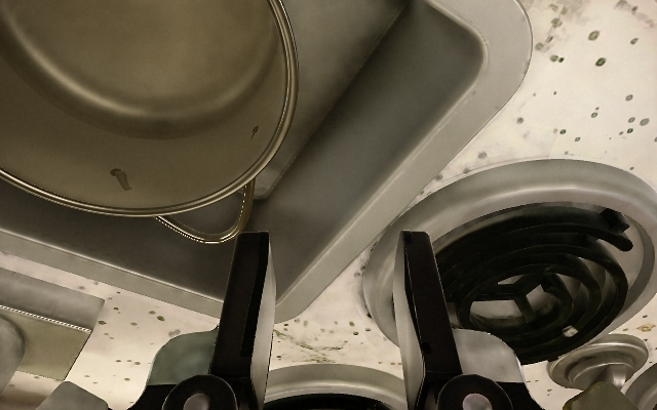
Q1. Identify whether the surface at (x=83, y=371) is left or right of the gripper in the image.
A1. left

Q2. Along the gripper's pointing direction, how far is the fingertip plane from the surface at (x=184, y=256) (cm)?
A2. 8 cm

Q3. Is my end effector aligned on the surface at (x=372, y=170) inside 1.8 cm?
A3. no

Q4. Looking down the gripper's axis, how far ahead of the tips is the surface at (x=83, y=371) (cm)?
A4. 6 cm

Q5. How far is the surface at (x=372, y=170) from where the picture was taken (cm)?
A5. 20 cm

Q6. So is the surface at (x=184, y=256) left of the fingers, or right of them?
A6. left

